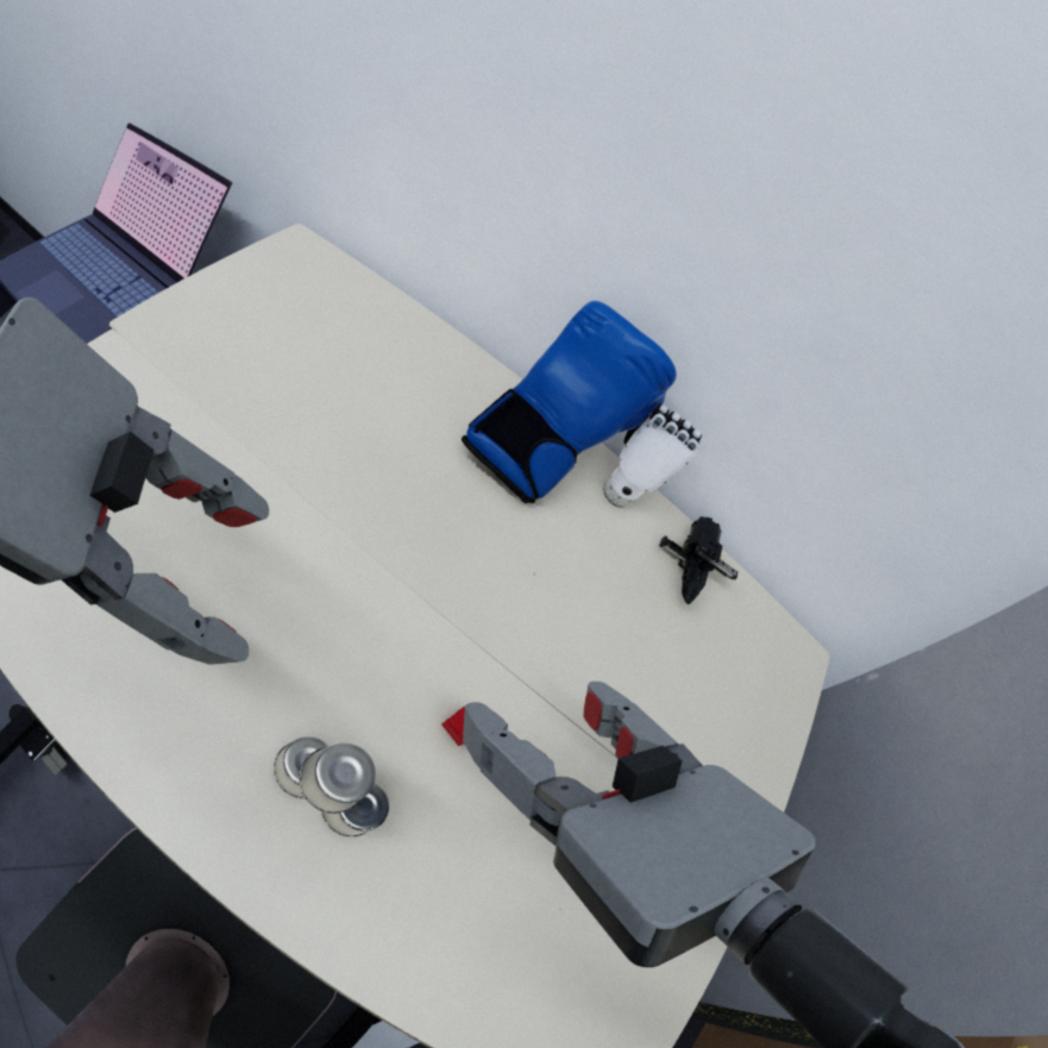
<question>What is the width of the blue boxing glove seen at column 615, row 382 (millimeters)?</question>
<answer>135 mm</answer>
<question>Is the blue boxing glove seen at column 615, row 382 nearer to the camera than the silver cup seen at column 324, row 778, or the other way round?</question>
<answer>the silver cup</answer>
